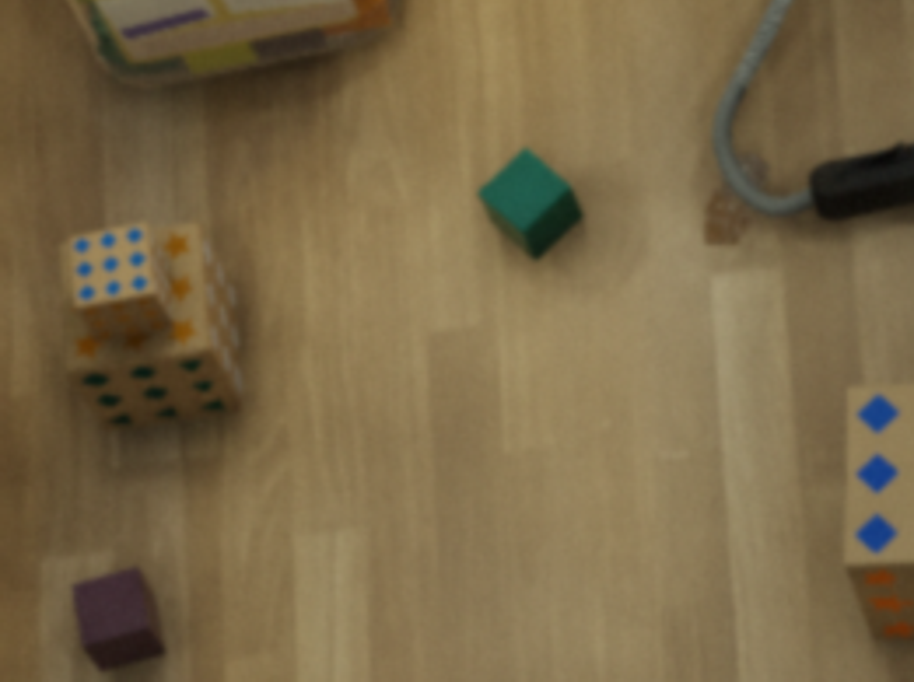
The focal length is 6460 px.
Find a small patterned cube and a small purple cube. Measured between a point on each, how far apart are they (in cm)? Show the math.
Small patterned cube: at (131, 302), depth ~ 232.8 cm
Small purple cube: at (124, 638), depth ~ 233.2 cm
Offset in the image plane ~ 12.1 cm
Depth offset = 233.2 - 232.8 = 0.4 cm
Distance = sqrt(offset in the image plane**2 + depth offset**2) = sqrt(12.1**2 + 0.4**2) = 12.1 cm
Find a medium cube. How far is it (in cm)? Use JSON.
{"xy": [120, 396], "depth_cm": 237.0}
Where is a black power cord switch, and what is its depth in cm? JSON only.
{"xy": [838, 190], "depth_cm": 237.3}
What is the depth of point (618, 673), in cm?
232.2
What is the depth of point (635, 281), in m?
2.39
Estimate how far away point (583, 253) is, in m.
2.40
